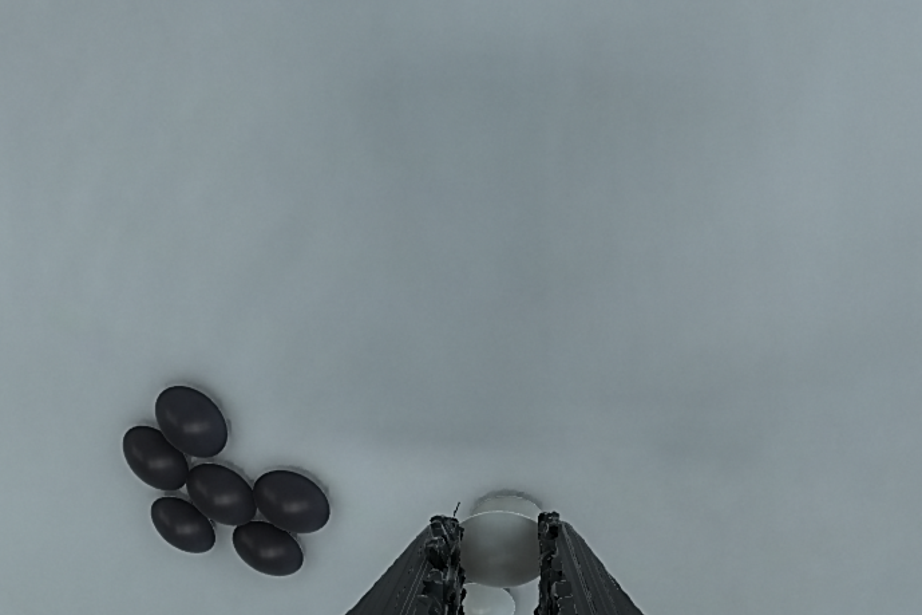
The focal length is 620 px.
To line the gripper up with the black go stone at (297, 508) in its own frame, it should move 44 millimetres left and 16 millimetres down.
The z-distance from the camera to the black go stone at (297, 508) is 120 millimetres.
